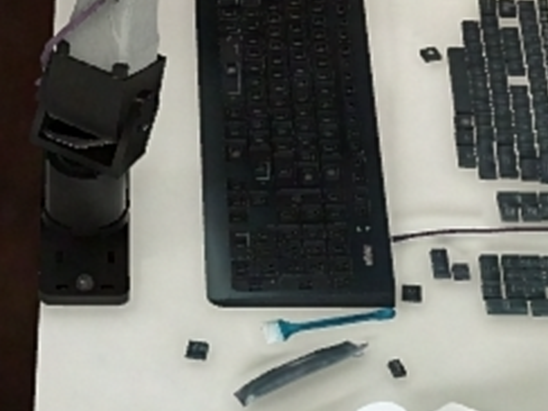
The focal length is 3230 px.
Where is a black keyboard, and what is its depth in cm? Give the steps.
Position in the image: (281, 214)
Edge pixels: (200, 143), (379, 136)
Span in pixels = √((379 − 200)² + (143 − 136)²) = 179 px
True span ≈ 14.7 cm
Depth = focal length × true span ÷ span in pixels = 3230 × 14.7 ÷ 179 = 265.3 cm
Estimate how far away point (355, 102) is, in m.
2.706
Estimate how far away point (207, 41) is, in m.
2.759
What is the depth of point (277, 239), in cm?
255.1
